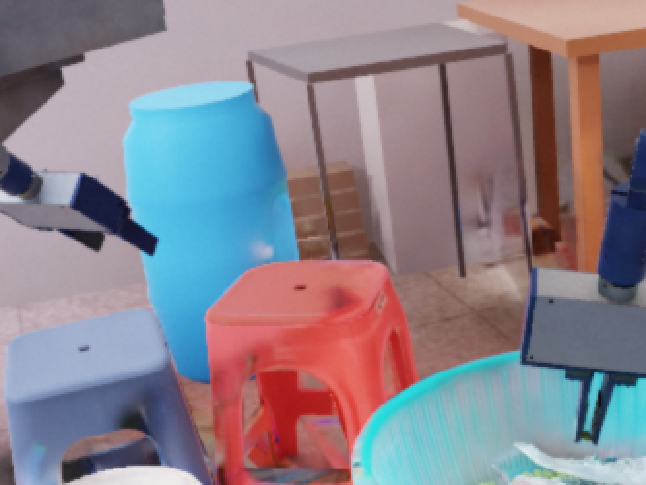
The distance of the spot at (596, 202) from the red plastic stool near (313, 328) is about 3.1ft.
The spot at (590, 466) lies at a distance from the spot at (377, 367) of about 2.3ft.
The distance between the camera and the red plastic stool near (313, 328) comes out to 6.0ft.
The spot at (590, 466) lies at roughly 3.9ft from the camera.
